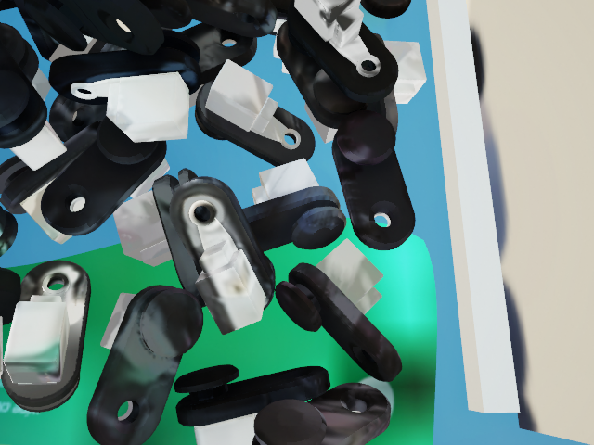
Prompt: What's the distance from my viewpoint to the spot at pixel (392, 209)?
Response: 182 mm

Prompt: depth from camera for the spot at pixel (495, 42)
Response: 195 mm

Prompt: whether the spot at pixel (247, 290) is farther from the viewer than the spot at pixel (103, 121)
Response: No

